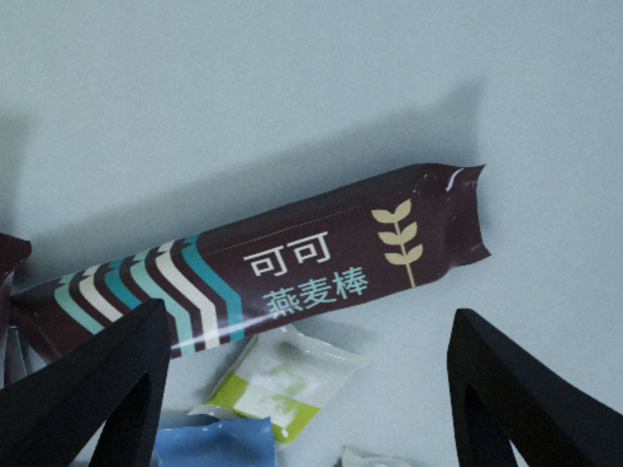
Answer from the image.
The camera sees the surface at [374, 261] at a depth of 6 in.
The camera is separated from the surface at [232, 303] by 7 in.
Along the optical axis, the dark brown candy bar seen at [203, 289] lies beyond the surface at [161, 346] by 2 in.
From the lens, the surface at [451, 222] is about 7 in away.
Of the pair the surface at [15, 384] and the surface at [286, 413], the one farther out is the surface at [286, 413].
